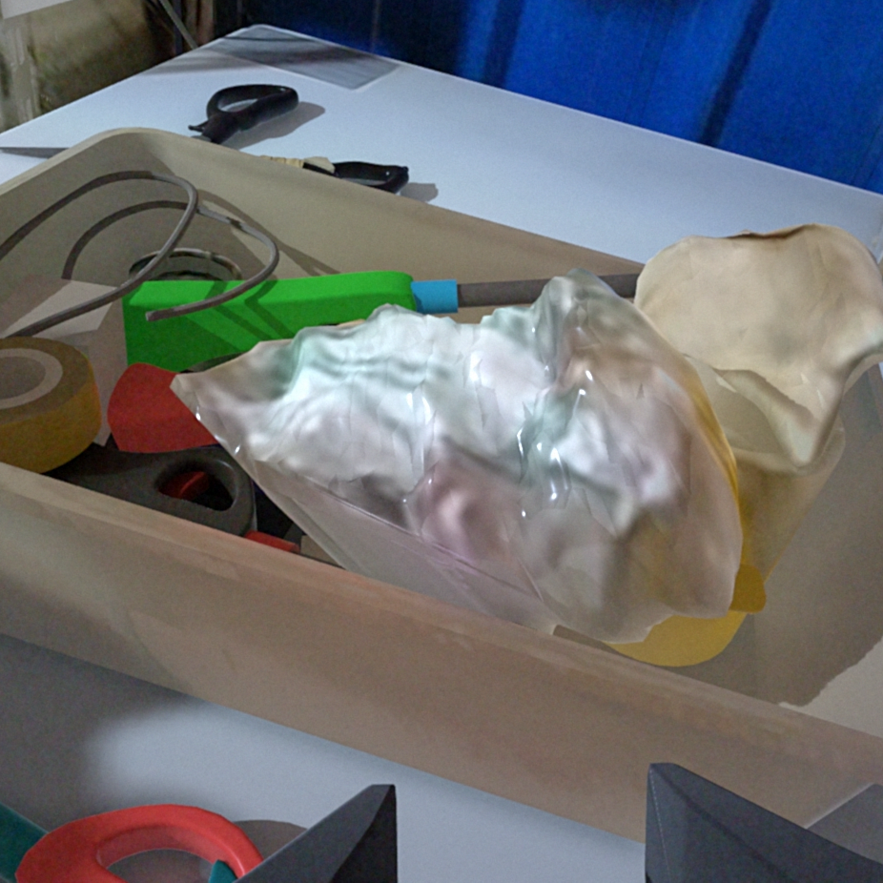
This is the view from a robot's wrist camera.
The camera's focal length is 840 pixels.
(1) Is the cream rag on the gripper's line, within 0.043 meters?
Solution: No
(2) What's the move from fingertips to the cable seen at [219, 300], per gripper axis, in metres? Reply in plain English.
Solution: The fingertips will meet the cable seen at [219, 300] after a gripper-frame move of 0.09 meters left, 0.05 meters up and 0.20 meters forward.
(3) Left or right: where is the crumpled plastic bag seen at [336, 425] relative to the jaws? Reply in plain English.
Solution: The crumpled plastic bag lies to the gripper's left.
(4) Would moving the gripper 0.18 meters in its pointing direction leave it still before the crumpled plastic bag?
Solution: No
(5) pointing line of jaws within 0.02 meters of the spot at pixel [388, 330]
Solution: No
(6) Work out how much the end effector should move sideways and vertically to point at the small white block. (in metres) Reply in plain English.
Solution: Getting the TCP in line with the small white block takes 0.13 meters left and 0.05 meters up.
